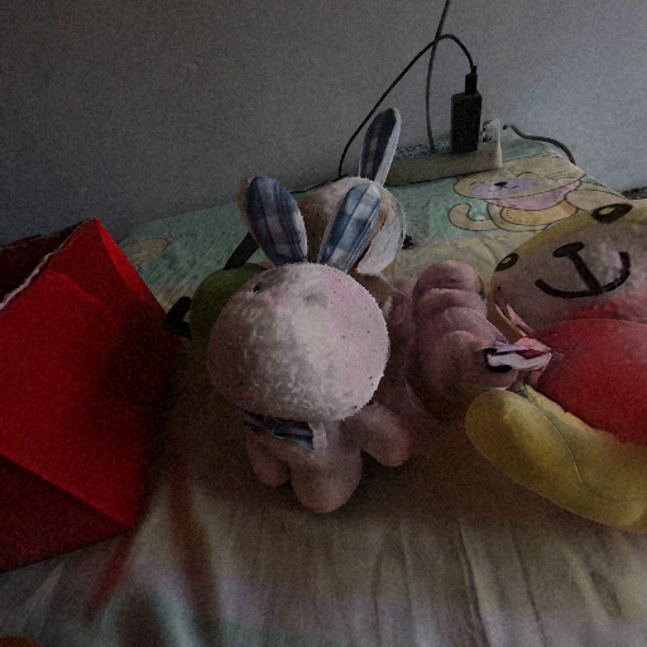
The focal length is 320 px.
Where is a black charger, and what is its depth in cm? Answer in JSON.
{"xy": [460, 132], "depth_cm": 40.1}
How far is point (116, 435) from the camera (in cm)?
18.6
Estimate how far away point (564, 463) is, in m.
0.104
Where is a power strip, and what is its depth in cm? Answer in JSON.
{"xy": [403, 166], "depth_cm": 45.9}
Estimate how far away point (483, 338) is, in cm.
12.7
